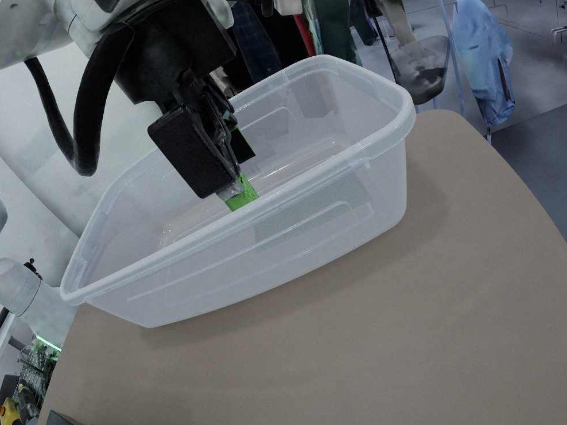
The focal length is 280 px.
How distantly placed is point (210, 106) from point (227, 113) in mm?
60

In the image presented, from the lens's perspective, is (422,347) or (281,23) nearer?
(422,347)

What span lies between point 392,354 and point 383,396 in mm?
28

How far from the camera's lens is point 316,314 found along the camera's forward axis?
203 mm

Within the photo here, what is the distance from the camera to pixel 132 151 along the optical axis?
1.837 m

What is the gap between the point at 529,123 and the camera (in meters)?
1.189

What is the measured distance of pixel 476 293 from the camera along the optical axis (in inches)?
6.05

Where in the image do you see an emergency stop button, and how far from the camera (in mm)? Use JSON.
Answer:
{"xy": [14, 404], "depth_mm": 361}

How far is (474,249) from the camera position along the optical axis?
0.173 m

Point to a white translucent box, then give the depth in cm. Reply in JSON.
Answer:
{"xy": [306, 163], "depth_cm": 33.8}

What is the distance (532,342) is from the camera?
11.1cm

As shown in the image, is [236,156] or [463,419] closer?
[463,419]

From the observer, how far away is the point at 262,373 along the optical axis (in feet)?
0.608

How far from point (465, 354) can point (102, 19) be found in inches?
11.54

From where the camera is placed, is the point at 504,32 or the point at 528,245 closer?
the point at 528,245

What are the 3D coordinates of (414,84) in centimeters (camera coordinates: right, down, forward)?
(46.9, -43.4, 83.7)

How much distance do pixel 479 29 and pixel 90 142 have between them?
1.243m

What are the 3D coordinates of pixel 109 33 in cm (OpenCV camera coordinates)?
(-9.4, -9.9, 11.1)

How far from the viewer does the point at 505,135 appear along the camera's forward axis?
124.8 centimetres
